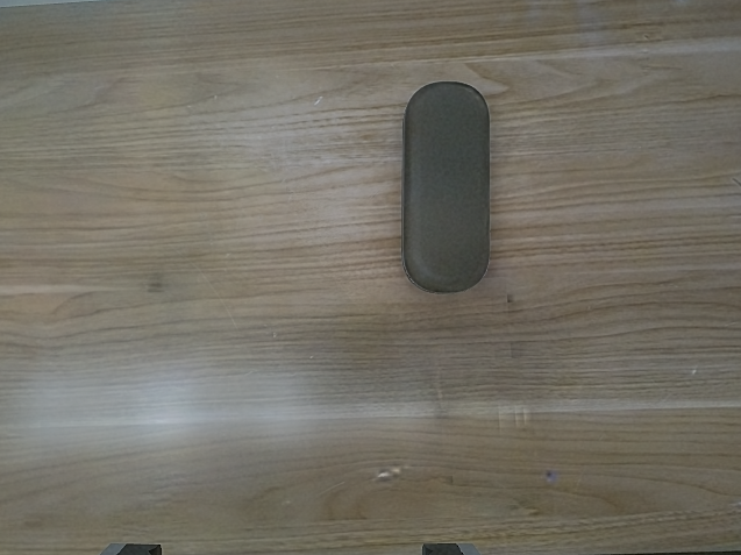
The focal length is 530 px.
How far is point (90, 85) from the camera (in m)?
0.436
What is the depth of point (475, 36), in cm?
43.2
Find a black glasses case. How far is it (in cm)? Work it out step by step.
Position in the image: (440, 240)
Opposite edges: (445, 81), (445, 294)
Apparent span = 294 − 81 = 213 px
True span ≈ 15.7 cm
Distance from the camera = focal length × true span ÷ apparent span = 530 × 15.7 ÷ 213 = 39.1 cm
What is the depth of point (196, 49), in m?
0.436
